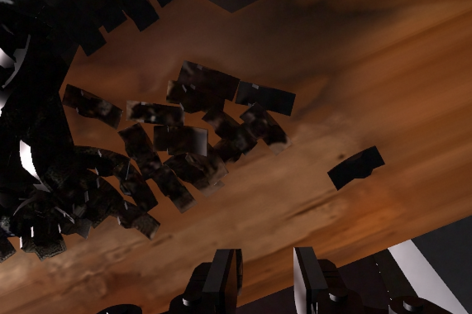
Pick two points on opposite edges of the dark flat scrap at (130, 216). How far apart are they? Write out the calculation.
Real span ~ 3.0 cm
Edge pixels: (109, 205), (156, 231)
Span in pixels = sqrt((156 - 109)**2 + (231 - 205)**2) = 54 px
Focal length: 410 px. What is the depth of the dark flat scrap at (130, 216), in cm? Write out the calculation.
Distance = focal length * real span / span in pixels = 410 * 3.0 / 54 = 22.8 cm
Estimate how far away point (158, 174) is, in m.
0.22
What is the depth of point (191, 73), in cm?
21.2
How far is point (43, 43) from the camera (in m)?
0.20
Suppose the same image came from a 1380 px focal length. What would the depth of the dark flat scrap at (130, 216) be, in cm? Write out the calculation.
Distance = focal length * real span / span in pixels = 1380 * 3.0 / 54 = 76.7 cm
